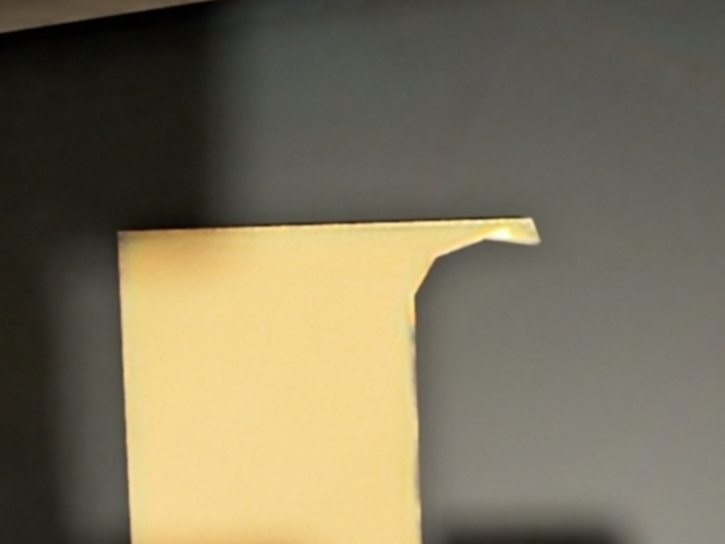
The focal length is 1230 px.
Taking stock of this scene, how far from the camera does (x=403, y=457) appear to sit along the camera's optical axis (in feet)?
0.41

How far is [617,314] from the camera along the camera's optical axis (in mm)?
131

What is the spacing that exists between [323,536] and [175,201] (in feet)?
0.13

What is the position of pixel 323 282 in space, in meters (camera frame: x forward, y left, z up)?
(0.127, 0.004, -0.001)

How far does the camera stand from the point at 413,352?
0.13 metres

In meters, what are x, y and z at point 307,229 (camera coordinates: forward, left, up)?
(0.127, 0.006, 0.004)

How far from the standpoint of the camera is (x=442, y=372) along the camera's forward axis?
0.13 metres

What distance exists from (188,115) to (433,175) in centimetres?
2.7

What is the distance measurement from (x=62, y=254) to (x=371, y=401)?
3.6 centimetres

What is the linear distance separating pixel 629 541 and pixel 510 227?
35 millimetres

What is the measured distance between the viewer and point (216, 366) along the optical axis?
0.12 metres

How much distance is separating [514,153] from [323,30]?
0.02m

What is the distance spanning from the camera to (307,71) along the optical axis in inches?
5.21

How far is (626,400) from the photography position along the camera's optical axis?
0.13 m

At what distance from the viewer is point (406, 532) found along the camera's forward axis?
12.4cm

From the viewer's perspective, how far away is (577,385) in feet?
0.42

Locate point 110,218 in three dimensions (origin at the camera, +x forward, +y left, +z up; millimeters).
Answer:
(130, 27, 6)
